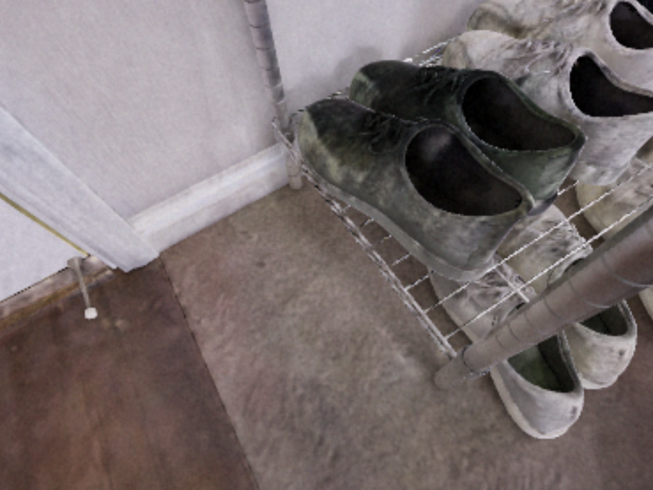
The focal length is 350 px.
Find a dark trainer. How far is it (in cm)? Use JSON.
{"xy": [459, 222], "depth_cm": 30.5}
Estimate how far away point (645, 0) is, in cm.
45.4
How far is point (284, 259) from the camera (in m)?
0.556
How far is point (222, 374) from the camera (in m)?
0.475
